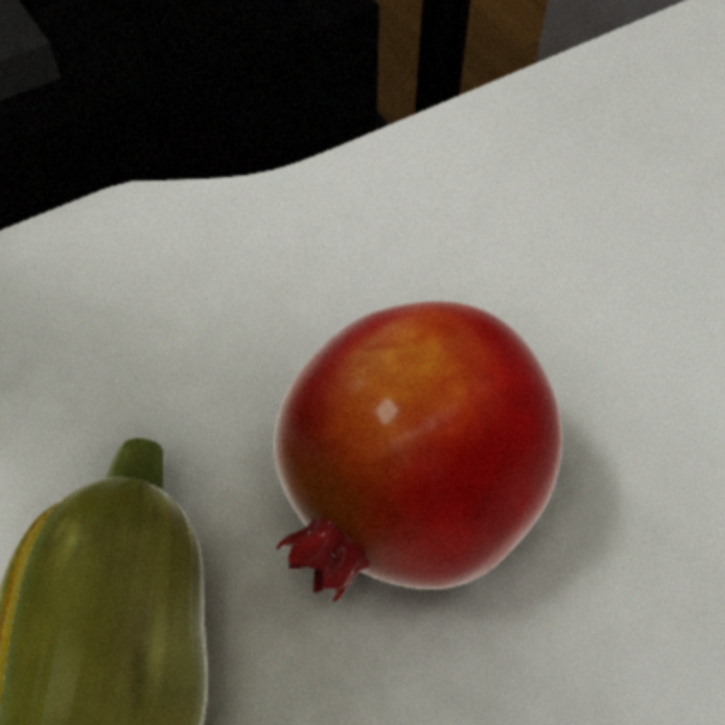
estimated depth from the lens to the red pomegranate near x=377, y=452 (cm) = 21.8
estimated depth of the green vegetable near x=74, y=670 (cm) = 20.8
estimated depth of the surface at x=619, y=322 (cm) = 32.1
